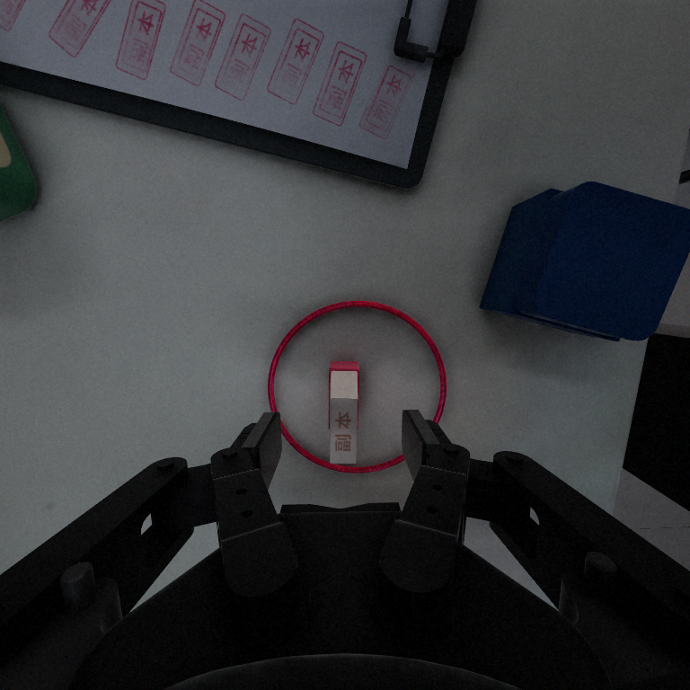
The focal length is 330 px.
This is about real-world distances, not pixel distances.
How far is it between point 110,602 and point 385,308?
170mm

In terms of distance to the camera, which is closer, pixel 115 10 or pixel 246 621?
pixel 246 621

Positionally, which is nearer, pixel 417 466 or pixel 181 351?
pixel 417 466

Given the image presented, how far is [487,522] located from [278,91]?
302 mm

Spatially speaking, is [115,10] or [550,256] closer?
[550,256]

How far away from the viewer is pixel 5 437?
0.723ft

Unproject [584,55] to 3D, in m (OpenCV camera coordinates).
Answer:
(0.133, -0.161, 0.182)

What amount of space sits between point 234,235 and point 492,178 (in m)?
0.16

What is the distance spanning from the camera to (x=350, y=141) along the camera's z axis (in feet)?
0.60

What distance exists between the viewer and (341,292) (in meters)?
0.20

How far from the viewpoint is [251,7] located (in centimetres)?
17.2

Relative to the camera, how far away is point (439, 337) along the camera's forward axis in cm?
20.9

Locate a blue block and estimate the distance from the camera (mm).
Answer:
(568,276), 147 mm

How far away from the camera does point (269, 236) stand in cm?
19.8

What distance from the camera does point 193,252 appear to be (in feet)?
0.66

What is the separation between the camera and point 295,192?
0.19m

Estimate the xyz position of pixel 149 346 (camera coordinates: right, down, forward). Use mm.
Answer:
(-125, 1, 210)

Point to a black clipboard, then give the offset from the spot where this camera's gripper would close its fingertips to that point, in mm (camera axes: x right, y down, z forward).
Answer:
(140, 111), offset (-112, -171, 30)

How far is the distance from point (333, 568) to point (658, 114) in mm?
280
